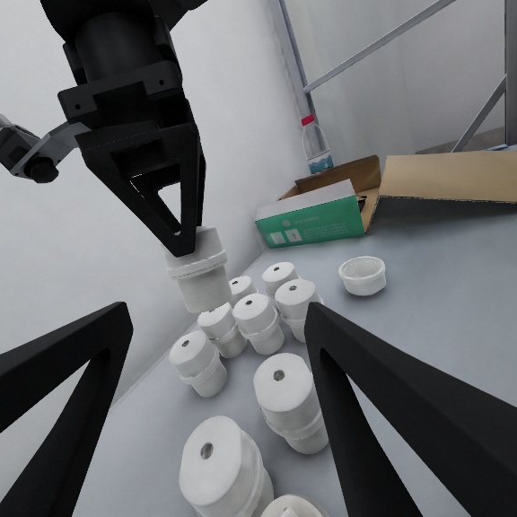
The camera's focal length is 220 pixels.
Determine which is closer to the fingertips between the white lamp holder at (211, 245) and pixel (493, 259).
white lamp holder at (211, 245)
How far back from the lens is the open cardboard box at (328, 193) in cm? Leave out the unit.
38.9
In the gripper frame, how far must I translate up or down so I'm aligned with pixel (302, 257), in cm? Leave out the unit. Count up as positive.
-14.7
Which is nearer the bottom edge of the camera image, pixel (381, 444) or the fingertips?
pixel (381, 444)
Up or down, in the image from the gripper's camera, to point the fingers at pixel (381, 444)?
down
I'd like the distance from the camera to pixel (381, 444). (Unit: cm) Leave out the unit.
15.6
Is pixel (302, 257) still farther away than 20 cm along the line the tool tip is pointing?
yes
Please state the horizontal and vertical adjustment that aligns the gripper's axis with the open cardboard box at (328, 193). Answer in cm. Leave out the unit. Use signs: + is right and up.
(17.0, -3.0)
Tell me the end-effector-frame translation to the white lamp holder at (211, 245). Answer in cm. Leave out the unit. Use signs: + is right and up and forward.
(-1.1, -1.5, 9.2)
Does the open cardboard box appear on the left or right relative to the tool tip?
right
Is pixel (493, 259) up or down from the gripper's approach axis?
down
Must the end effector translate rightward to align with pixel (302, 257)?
yes
